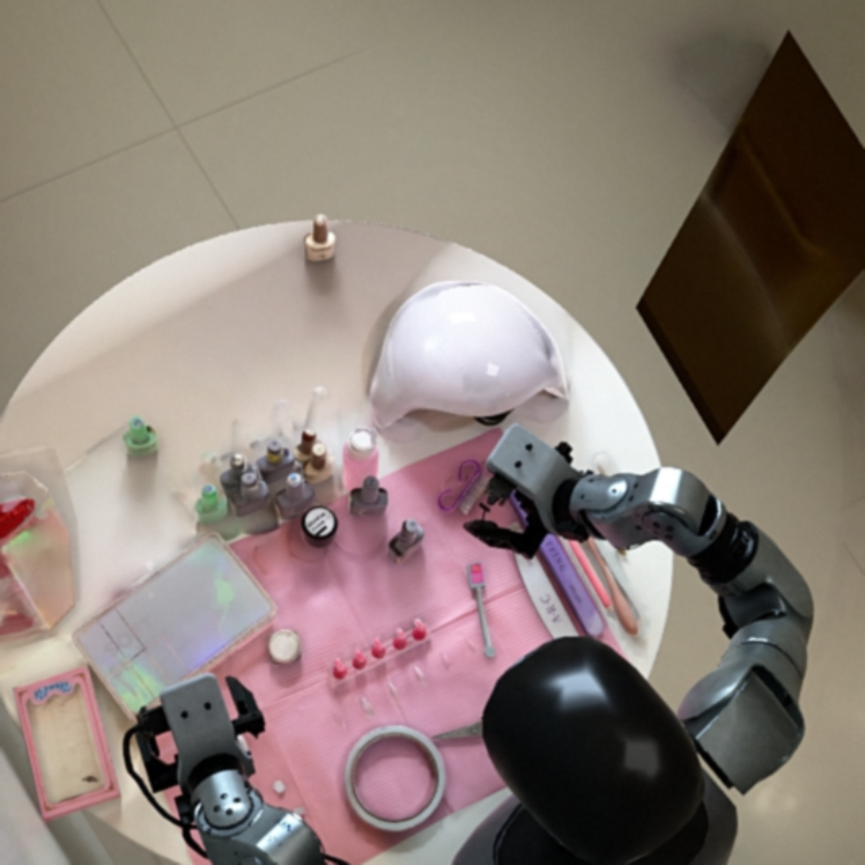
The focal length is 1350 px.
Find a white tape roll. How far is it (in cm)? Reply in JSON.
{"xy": [353, 796], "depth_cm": 126.5}
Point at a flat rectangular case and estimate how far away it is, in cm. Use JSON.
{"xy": [210, 600], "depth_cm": 130.6}
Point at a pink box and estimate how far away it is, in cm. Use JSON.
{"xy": [70, 729], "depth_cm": 125.3}
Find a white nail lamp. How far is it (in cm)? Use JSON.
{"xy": [427, 362], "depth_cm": 135.8}
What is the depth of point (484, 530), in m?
1.29
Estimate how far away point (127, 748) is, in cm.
112.1
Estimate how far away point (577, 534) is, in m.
1.21
